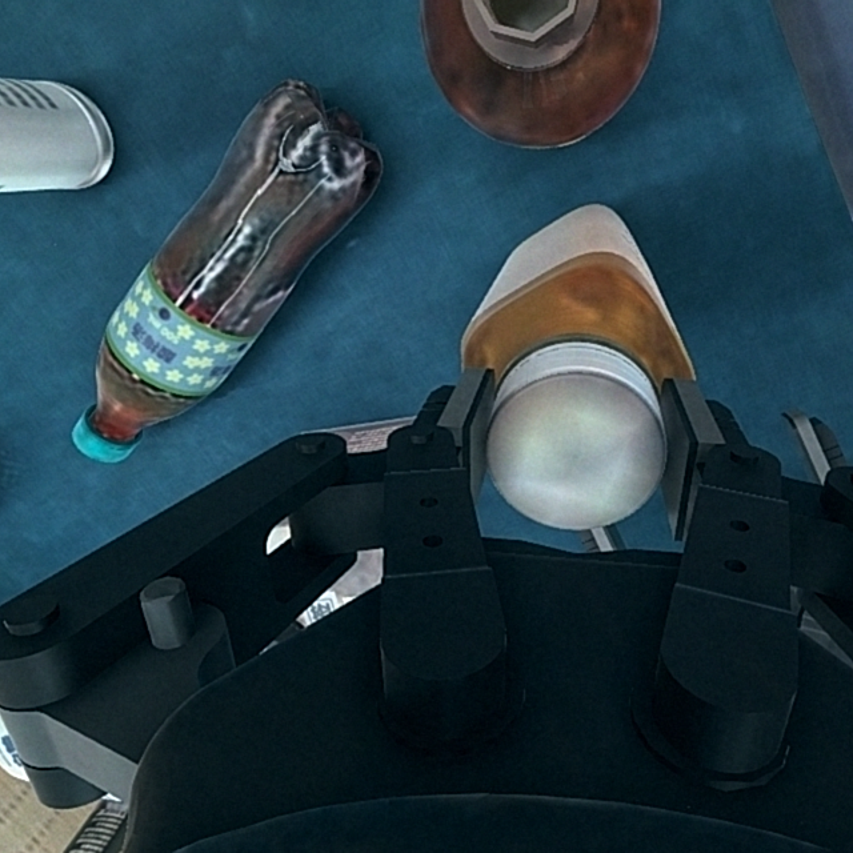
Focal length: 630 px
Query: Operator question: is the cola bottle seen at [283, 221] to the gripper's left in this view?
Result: Yes.
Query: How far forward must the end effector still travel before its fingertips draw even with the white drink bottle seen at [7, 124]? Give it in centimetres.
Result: Close to 13.5 centimetres.
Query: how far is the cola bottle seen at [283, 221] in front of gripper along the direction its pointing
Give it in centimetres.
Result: The cola bottle seen at [283, 221]: 14.4 centimetres.
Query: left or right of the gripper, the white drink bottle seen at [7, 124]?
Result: My answer: left.
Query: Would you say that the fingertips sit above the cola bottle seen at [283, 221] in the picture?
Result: No.
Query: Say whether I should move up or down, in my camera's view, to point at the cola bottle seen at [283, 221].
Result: Up from the camera's view.
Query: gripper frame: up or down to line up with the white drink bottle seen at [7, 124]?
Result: Go up.
